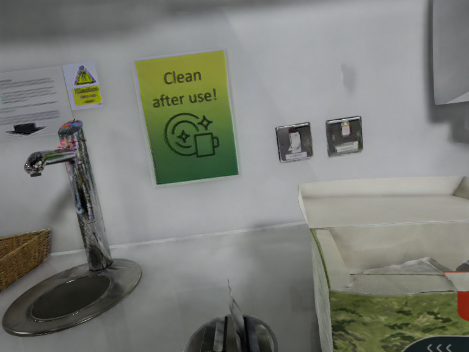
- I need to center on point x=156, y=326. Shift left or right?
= left
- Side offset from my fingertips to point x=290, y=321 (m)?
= 0.073 to the right
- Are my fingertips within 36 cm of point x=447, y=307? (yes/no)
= yes
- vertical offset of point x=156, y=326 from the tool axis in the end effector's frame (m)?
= 0.110 down
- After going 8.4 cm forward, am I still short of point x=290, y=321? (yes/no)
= yes
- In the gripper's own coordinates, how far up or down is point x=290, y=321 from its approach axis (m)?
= 0.092 down
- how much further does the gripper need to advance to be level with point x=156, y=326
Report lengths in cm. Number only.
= 20.0
